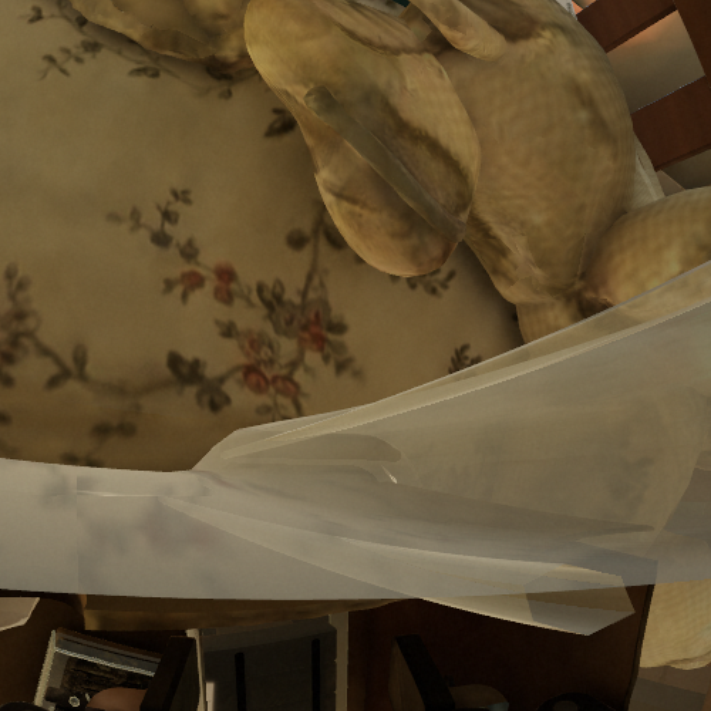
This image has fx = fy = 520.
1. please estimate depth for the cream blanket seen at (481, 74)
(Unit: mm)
129
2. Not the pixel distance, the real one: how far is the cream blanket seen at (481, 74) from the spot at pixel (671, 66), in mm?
1456
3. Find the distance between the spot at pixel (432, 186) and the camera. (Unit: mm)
123
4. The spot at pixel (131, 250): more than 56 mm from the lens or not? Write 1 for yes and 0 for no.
1
